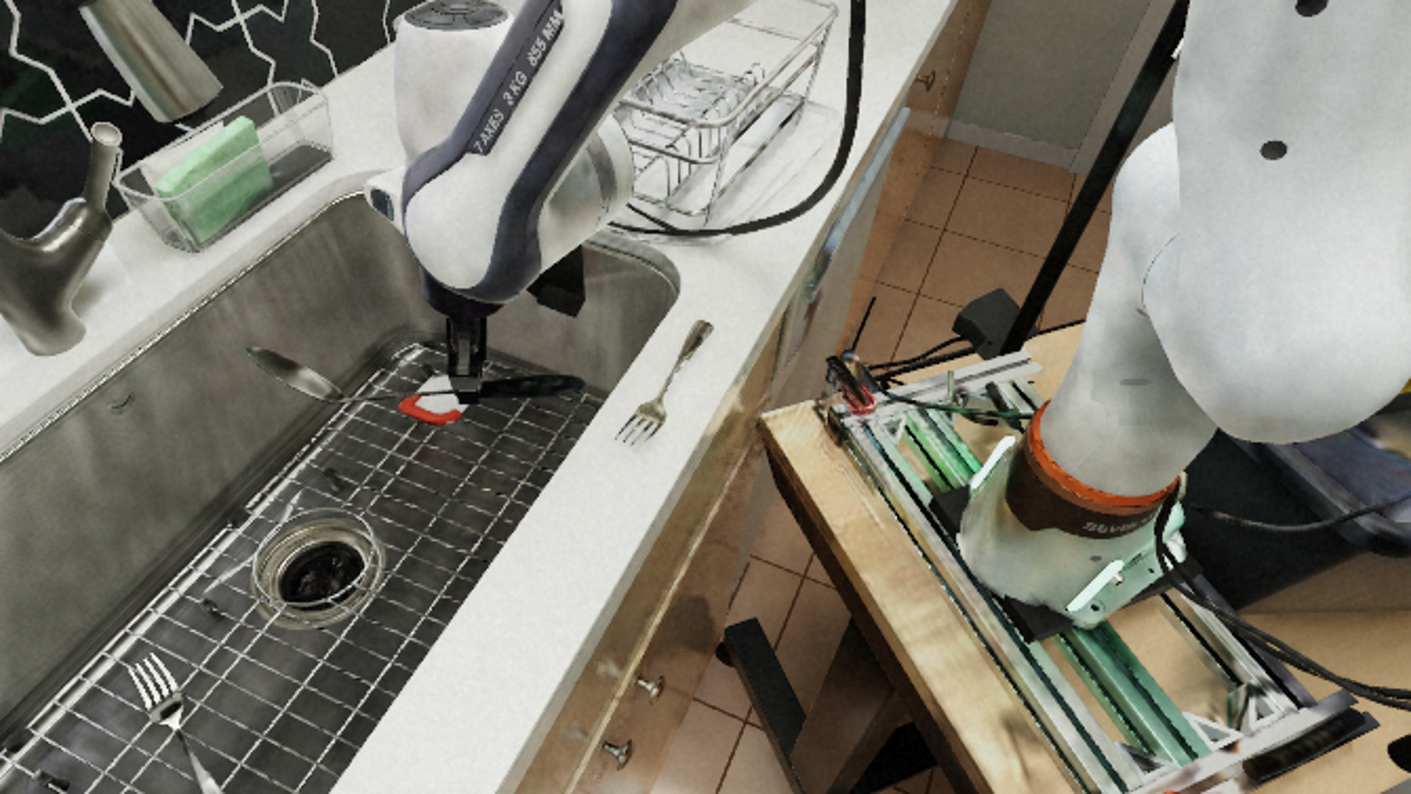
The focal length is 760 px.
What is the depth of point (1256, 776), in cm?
63.0
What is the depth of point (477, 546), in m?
0.809
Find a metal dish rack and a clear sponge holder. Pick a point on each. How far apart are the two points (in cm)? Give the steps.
Metal dish rack: pixel (828, 22), depth ≈ 80.5 cm
Clear sponge holder: pixel (300, 133), depth ≈ 77.8 cm
Gap in the image plane ≈ 56.3 cm
Depth gap = 80.5 − 77.8 = 2.7 cm
Straight-line distance = √(gap in the image plane² + depth gap²) = √(56.3² + 2.7²) = 56.4 cm
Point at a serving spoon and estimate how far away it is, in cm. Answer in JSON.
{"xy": [279, 367], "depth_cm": 75.9}
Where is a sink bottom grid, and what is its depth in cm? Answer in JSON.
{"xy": [215, 613], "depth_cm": 76.3}
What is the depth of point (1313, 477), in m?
0.617
